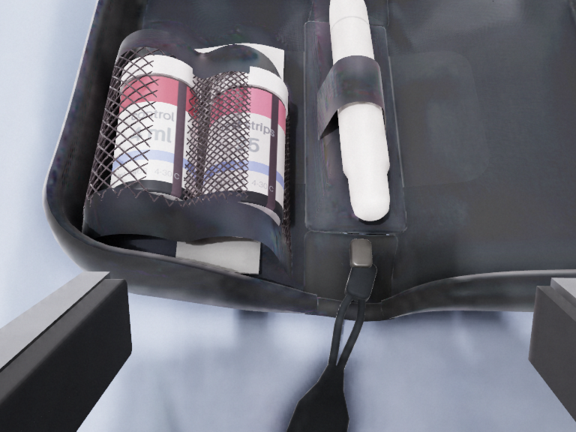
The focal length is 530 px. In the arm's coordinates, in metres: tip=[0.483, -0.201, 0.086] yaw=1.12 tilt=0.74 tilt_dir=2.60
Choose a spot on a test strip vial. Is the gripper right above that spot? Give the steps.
Test strip vial: pixel (264, 136)
Spot straight below the gripper: (298, 400)
Error right in the picture ~ -0.014 m
Error up in the picture ~ 0.072 m
Picture right, in the arm's axes = (cos(yaw), sin(yaw)) = (cos(1.12), sin(1.12)) = (0.436, 0.900)
Picture up, in the arm's axes = (-sin(yaw), cos(yaw)) = (-0.900, 0.436)
Move = error right * picture right + error up * picture up = -0.014 * (0.436, 0.900) + 0.072 * (-0.900, 0.436) = (-0.071, 0.019) m
Goal = tip + move = (0.483, -0.201) + (-0.071, 0.019) = (0.412, -0.182) m
Distance to move = sqrt((-0.071)**2 + 0.019**2) = 0.073 m
Lined up (within 0.02 m)? 0.073 >= 0.02, so no
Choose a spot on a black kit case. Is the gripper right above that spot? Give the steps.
Black kit case: pixel (547, 118)
Spot straight below the gripper: (298, 400)
Error right in the picture ~ 0.088 m
Error up in the picture ~ 0.101 m
Picture right, in the arm's axes = (cos(yaw), sin(yaw)) = (cos(1.12), sin(1.12)) = (0.436, 0.900)
Picture up, in the arm's axes = (-sin(yaw), cos(yaw)) = (-0.900, 0.436)
Move = error right * picture right + error up * picture up = 0.088 * (0.436, 0.900) + 0.101 * (-0.900, 0.436) = (-0.053, 0.123) m
Goal = tip + move = (0.483, -0.201) + (-0.053, 0.123) = (0.430, -0.078) m
Distance to move = sqrt((-0.053)**2 + 0.123**2) = 0.134 m
Lined up (within 0.02 m)? 0.134 >= 0.02, so no
